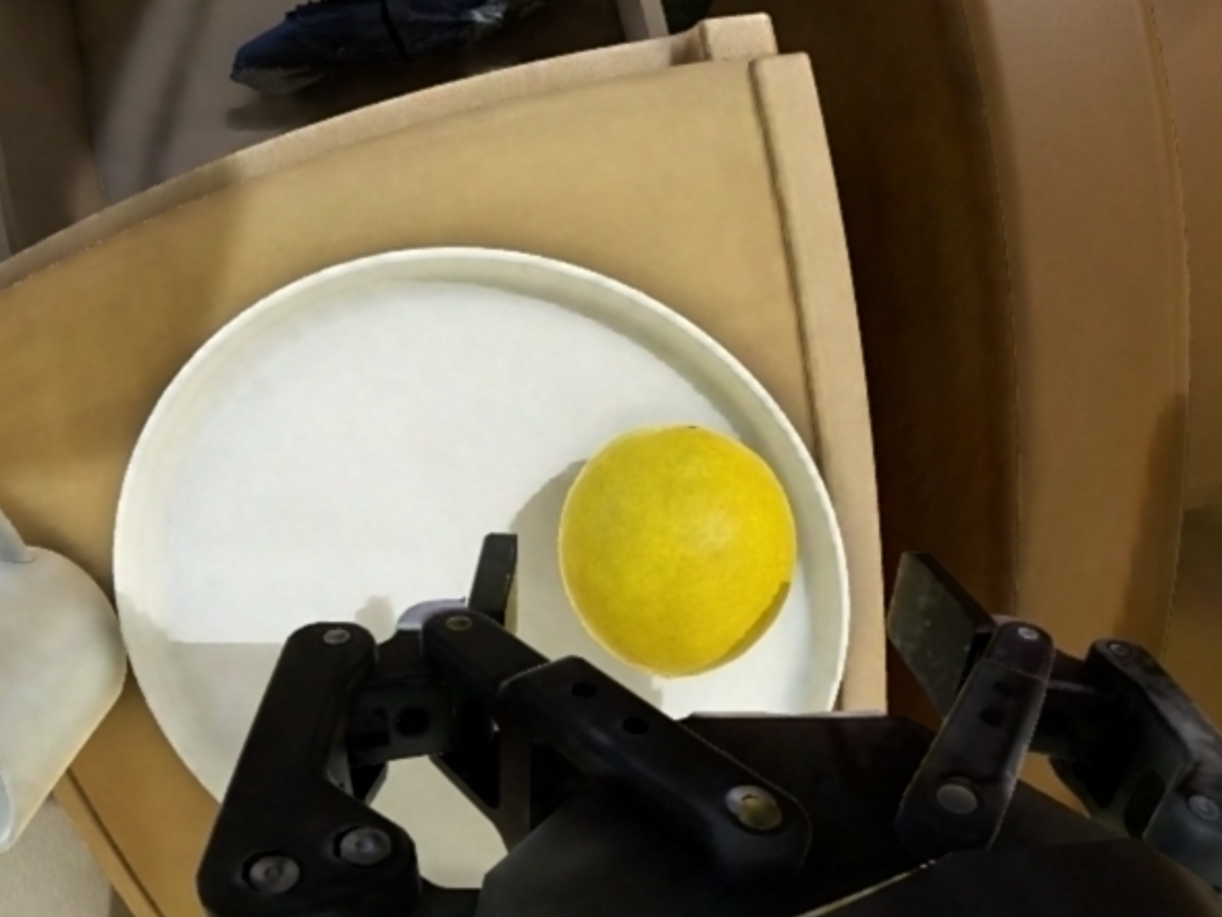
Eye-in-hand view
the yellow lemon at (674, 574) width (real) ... 6.3 centimetres.
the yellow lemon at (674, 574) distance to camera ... 18.6 centimetres.
